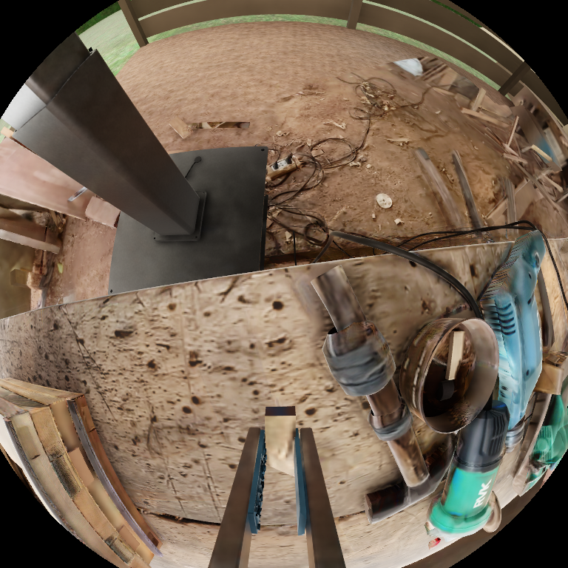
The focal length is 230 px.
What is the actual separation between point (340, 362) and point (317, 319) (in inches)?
1.91

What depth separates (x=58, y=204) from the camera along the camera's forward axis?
76.6 centimetres

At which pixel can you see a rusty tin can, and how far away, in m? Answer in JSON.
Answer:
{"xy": [426, 365], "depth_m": 0.146}

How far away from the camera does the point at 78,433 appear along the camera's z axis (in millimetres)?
140

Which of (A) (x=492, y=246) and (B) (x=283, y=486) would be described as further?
(A) (x=492, y=246)

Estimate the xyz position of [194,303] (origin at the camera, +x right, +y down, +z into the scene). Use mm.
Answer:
(-80, 18, 191)

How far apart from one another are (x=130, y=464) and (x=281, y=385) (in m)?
0.230

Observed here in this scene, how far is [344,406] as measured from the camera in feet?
0.598

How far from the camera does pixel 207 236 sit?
2.221 feet

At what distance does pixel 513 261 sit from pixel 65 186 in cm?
175.4

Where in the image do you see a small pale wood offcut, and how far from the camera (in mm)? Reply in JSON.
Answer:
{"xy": [454, 340], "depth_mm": 174}

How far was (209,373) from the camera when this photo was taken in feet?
0.606

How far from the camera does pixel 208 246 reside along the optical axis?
2.210ft

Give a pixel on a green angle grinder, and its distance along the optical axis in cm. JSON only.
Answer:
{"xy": [472, 444], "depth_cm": 13.4}

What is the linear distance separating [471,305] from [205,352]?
277 millimetres

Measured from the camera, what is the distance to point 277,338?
18.9cm

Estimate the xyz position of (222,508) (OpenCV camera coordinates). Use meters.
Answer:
(-0.073, 0.264, 0.165)

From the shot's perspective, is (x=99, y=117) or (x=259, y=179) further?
(x=259, y=179)

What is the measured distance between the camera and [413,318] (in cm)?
19.2

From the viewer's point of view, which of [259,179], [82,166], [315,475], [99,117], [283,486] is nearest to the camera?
[315,475]
